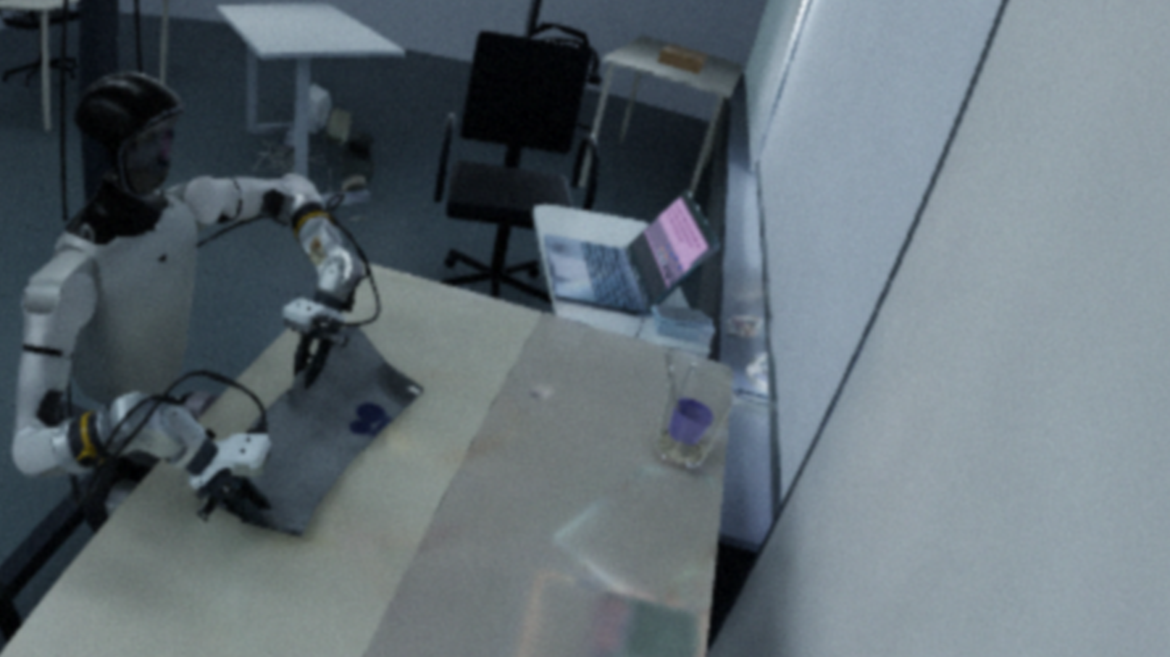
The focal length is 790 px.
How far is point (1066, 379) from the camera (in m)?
0.626
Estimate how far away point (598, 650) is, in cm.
93.1
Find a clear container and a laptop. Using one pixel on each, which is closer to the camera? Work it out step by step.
Clear container: pixel (674, 442), depth: about 122.4 cm
Laptop: pixel (679, 248), depth: about 196.3 cm
Comparison: 122.4 < 196.3
Closer to the camera: clear container
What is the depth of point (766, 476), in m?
1.757
